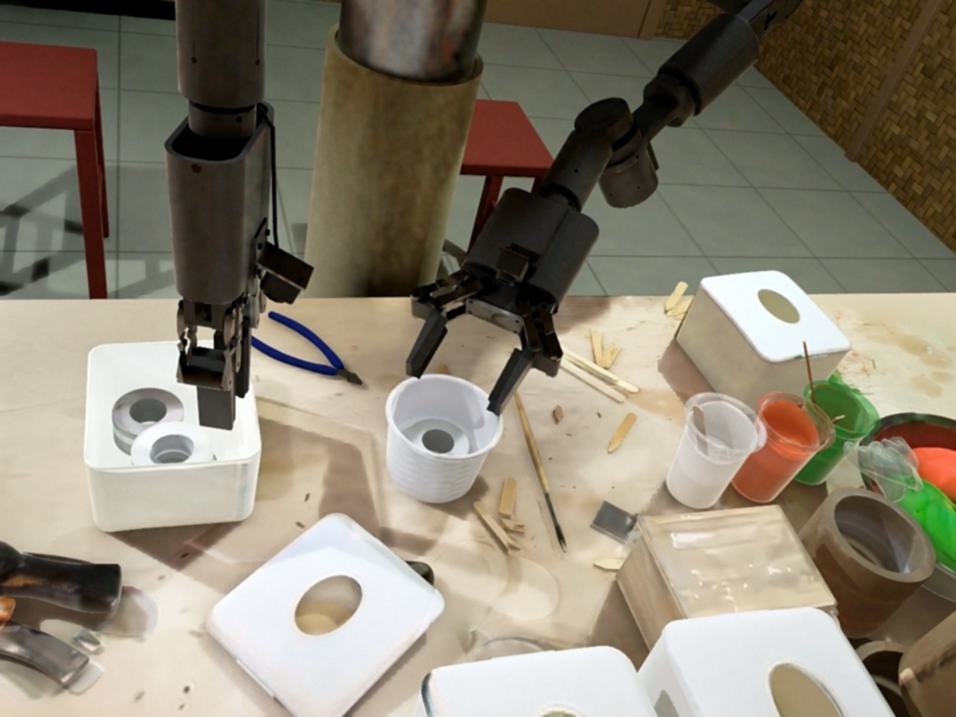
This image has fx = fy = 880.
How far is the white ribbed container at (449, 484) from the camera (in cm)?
74.2
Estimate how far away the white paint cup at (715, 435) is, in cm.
79.4
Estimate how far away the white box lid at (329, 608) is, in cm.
61.8
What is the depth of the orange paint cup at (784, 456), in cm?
80.7
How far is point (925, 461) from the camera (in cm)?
84.4
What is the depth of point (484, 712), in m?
0.430
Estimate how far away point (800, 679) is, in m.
0.551
